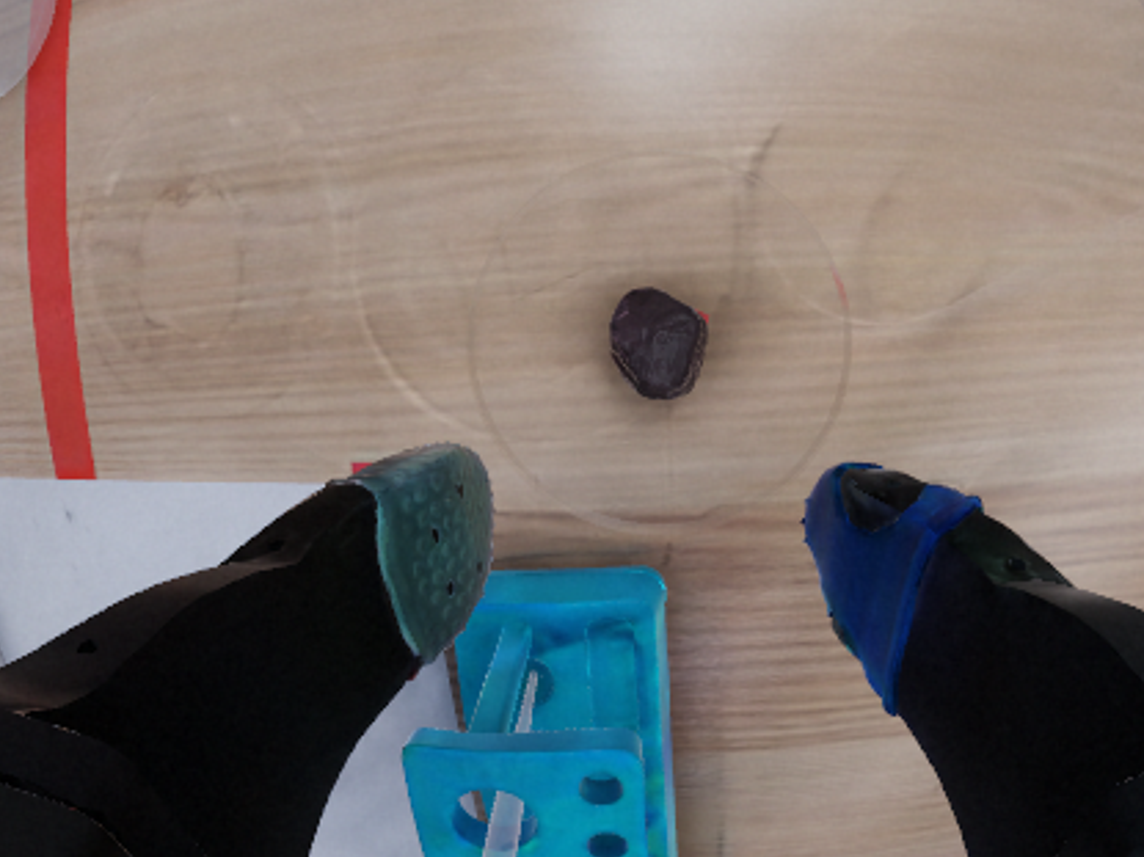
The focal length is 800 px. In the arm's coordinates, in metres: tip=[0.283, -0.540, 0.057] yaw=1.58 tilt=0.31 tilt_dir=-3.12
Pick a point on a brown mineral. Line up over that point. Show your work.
Brown mineral: at (643, 356)
Going straight down, the gripper lands at: (651, 386)
Error right in the picture ≈ -0.002 m
Error up in the picture ≈ 0.007 m
Picture right, in the arm's axes = (cos(yaw), sin(yaw)) = (cos(1.58), sin(1.58)) = (-0.009, 1.000)
Picture up, in the arm's axes = (-sin(yaw), cos(yaw)) = (-1.000, -0.009)
Move = error right · picture right + error up · picture up = -0.002 · (-0.009, 1.000) + 0.007 · (-1.000, -0.009) = (-0.007, -0.002) m
Goal = tip + move = (0.283, -0.540) + (-0.007, -0.002) = (0.276, -0.542) m
Length of the move = √((-0.007)² + (-0.002)²) = 0.007 m
Lined up to begin with (within 0.02 m)? 0.007 < 0.02, so yes
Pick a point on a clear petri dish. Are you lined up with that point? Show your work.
Clear petri dish: at (745, 249)
Going straight down, the gripper lands at: (651, 386)
Error right in the picture ≈ 0.023 m
Error up in the picture ≈ 0.032 m
Picture right, in the arm's axes = (cos(yaw), sin(yaw)) = (cos(1.58), sin(1.58)) = (-0.009, 1.000)
Picture up, in the arm's axes = (-sin(yaw), cos(yaw)) = (-1.000, -0.009)
Move = error right · picture right + error up · picture up = 0.023 · (-0.009, 1.000) + 0.032 · (-1.000, -0.009) = (-0.032, 0.023) m
Goal = tip + move = (0.283, -0.540) + (-0.032, 0.023) = (0.251, -0.517) m
Length of the move = √((-0.032)² + 0.023²) = 0.039 m
Lined up (within 0.02 m)? 0.039 ≥ 0.02, so no
